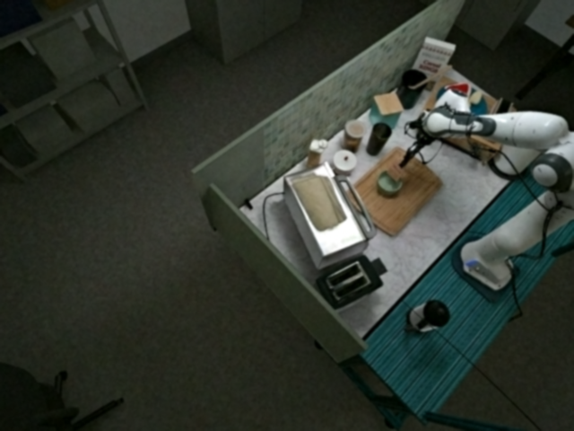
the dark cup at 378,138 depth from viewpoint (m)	1.69
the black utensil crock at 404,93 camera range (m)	1.88
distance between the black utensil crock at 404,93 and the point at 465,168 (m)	0.49
